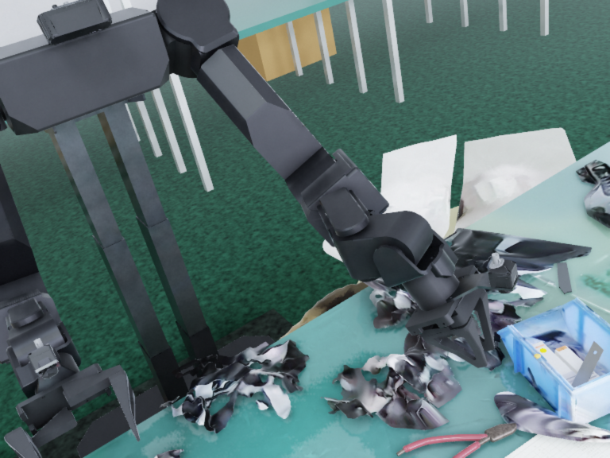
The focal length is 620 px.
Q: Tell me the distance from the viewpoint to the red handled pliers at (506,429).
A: 793 millimetres.
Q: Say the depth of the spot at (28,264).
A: 1052 millimetres.
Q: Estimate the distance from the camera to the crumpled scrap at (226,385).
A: 969 millimetres.
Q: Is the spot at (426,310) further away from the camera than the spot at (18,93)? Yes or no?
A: No.
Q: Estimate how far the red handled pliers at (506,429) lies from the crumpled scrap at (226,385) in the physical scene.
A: 420 millimetres.
